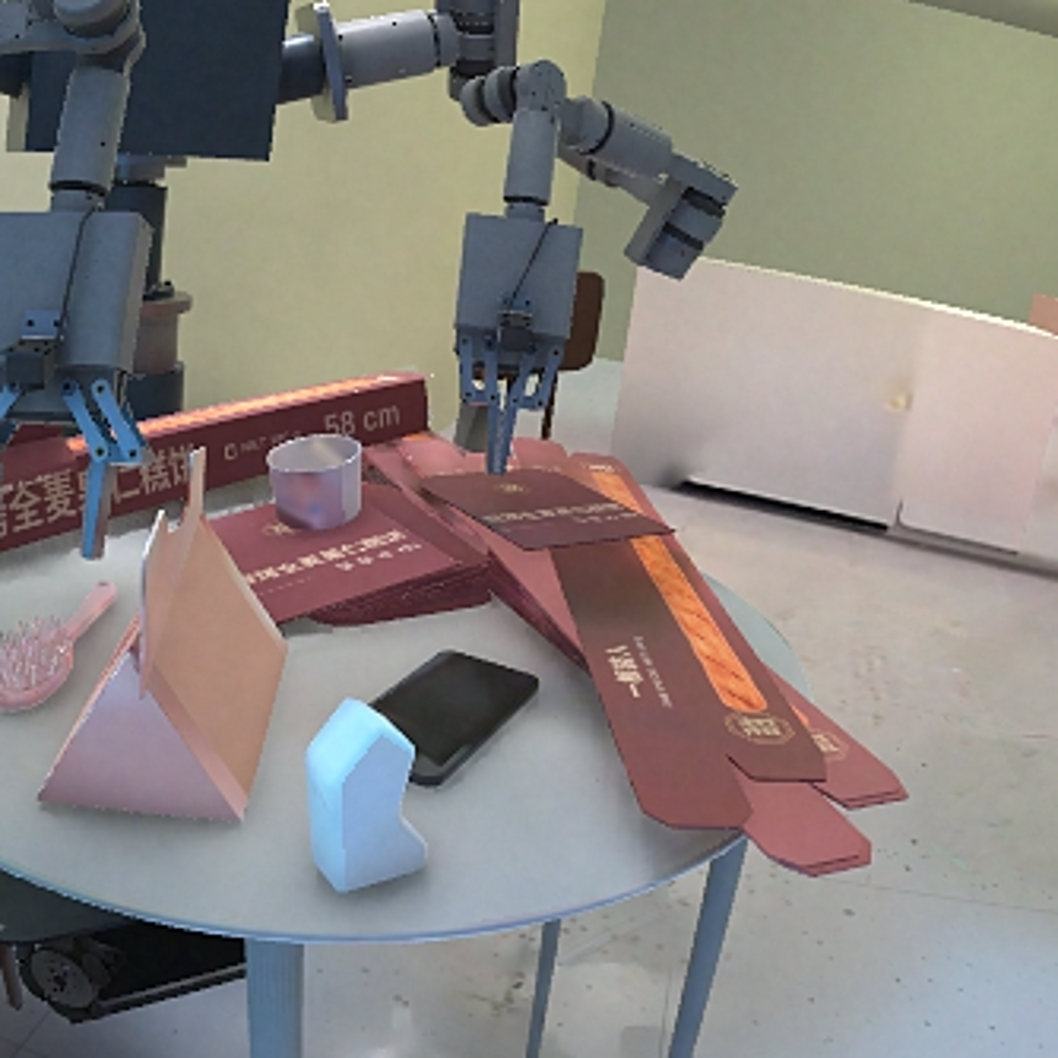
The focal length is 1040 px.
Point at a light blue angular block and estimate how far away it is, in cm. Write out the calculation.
Pixel: (372, 822)
Endpoints: (307, 800), (405, 787)
Apparent size = sqrt((405 - 307)^2 + (800 - 787)^2) = 99 px
Real size: about 4.3 cm
Depth = focal length * real size / apparent size = 1040 * 4.3 / 99 = 45.2 cm
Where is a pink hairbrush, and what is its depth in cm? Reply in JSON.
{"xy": [4, 688], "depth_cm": 53.2}
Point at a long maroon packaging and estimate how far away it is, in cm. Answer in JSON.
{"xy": [676, 768], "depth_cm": 51.7}
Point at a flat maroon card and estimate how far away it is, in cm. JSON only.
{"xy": [508, 498], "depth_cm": 90.9}
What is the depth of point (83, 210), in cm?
54.9
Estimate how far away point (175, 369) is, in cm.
110.9
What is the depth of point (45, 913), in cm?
103.0
